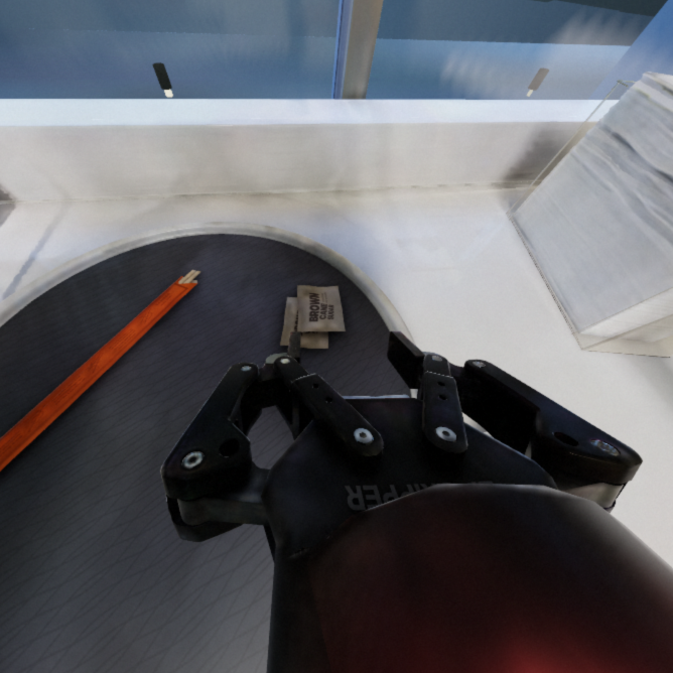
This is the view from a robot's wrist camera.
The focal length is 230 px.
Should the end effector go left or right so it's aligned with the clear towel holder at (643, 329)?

right

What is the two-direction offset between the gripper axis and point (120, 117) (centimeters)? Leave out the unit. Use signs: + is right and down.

[-28.0, -22.9]

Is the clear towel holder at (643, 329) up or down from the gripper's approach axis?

down

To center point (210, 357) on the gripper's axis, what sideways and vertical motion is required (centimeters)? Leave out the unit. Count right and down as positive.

[-12.3, 4.2]

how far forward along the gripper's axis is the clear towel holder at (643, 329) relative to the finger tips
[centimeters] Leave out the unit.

4.3

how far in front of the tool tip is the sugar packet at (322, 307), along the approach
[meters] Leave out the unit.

0.088

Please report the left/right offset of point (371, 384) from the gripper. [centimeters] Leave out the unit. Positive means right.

3.6

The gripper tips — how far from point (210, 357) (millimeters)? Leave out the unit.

141

